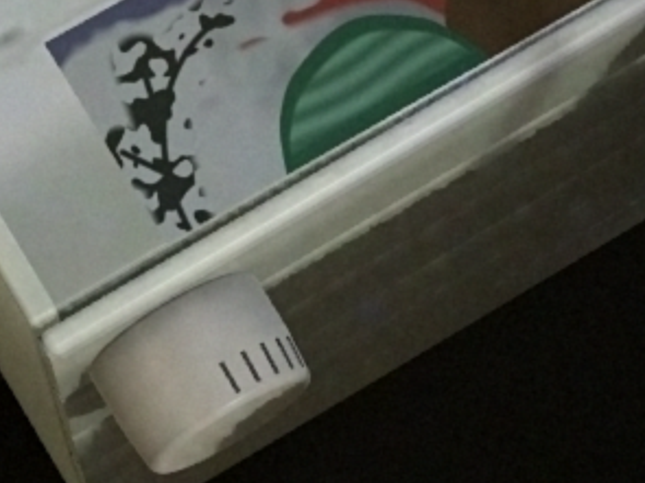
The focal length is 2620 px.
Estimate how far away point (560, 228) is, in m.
1.139
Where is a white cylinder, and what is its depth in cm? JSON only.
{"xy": [195, 374], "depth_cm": 81.3}
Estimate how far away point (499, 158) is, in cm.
91.6
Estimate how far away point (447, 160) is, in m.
0.868
